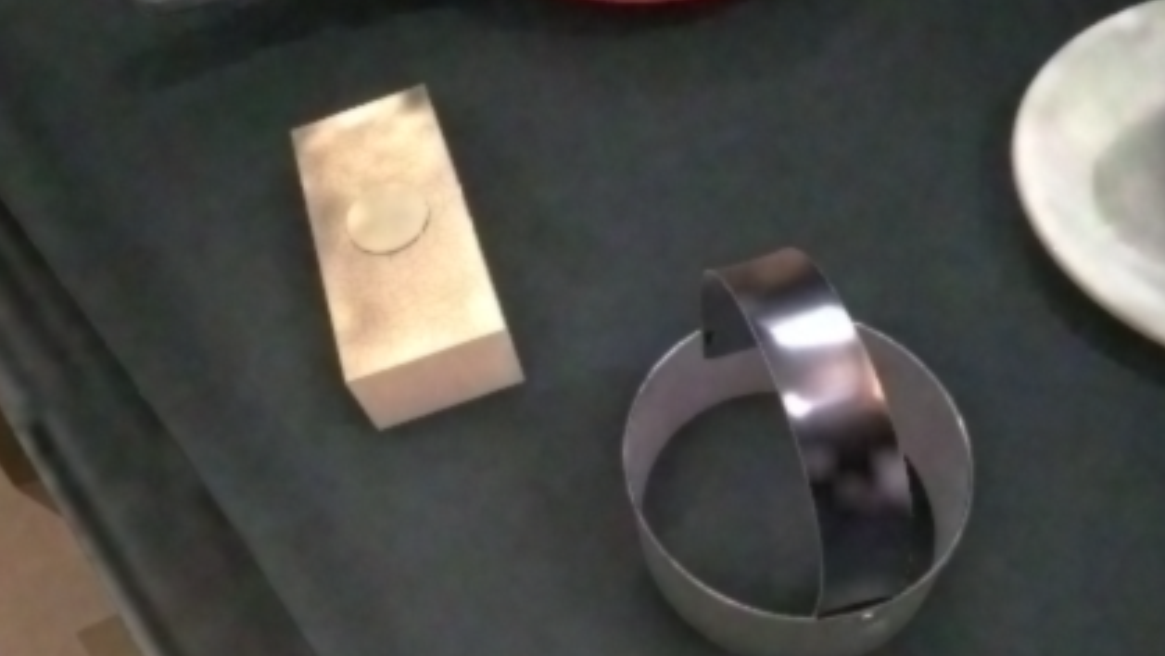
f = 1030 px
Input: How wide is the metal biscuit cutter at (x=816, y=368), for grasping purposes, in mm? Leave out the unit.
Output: 57
